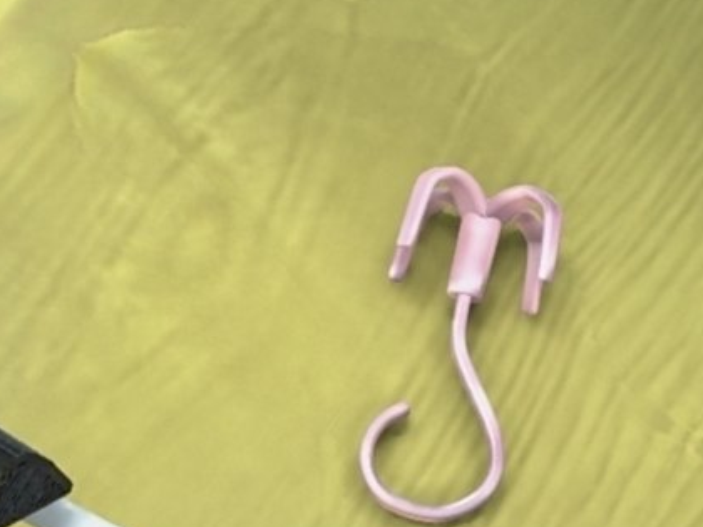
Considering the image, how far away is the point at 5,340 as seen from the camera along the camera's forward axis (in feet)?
2.939

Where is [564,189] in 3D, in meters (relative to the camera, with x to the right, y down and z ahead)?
(0.075, -0.026, 0.946)

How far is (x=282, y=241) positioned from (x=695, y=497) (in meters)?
0.165

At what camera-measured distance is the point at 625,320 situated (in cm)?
92.4

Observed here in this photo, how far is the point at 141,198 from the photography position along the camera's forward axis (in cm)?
92.6

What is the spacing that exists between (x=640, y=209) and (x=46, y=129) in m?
0.208

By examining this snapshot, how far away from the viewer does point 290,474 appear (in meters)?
0.884

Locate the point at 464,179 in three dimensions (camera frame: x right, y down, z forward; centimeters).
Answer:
(3.7, -2.7, 88.8)

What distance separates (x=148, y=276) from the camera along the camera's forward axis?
913 mm

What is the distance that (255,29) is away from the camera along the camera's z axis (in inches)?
37.94

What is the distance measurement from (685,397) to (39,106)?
0.797 feet

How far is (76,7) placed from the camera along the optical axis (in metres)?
0.960

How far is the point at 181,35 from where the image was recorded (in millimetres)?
959

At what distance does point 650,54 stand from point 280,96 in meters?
0.136
